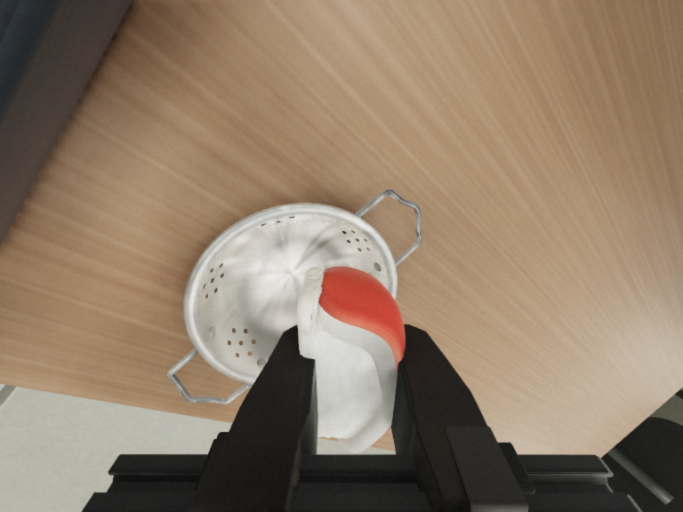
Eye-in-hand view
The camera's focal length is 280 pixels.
<question>Out of the silver colander seen at x=289, y=244 and the spot at x=487, y=303, which one is the farther away?</question>
<answer>The spot at x=487, y=303.</answer>
<question>Give me the range from the camera to the spot at x=443, y=236.</question>
<answer>About 7.5 inches.</answer>
<question>In the actual world, the spot at x=588, y=411 is how far from the silver colander seen at x=289, y=244?</question>
<answer>About 20.9 inches.</answer>
<question>How far is the spot at x=537, y=202 from me, looking through this camera?</question>
<answer>About 8.0 inches.</answer>
<question>the depth at the spot at x=588, y=411?</question>
<answer>About 16.4 inches.</answer>
